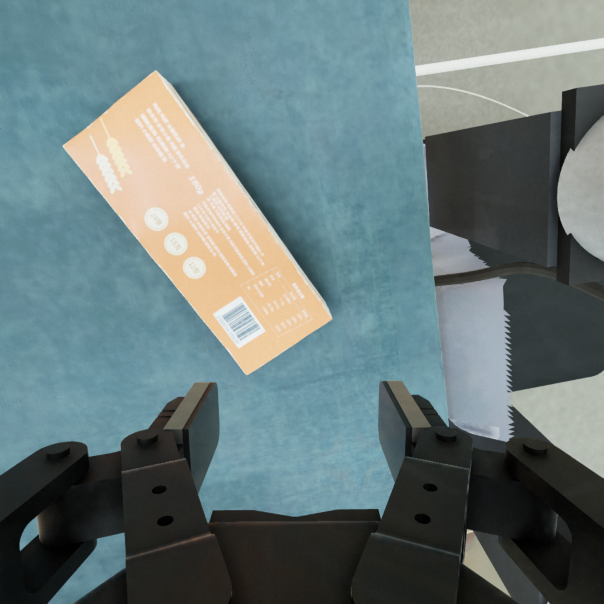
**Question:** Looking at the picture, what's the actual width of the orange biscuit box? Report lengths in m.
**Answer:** about 0.090 meters

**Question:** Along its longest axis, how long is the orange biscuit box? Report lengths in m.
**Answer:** about 0.223 meters

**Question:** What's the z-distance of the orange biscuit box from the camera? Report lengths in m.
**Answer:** about 0.335 meters

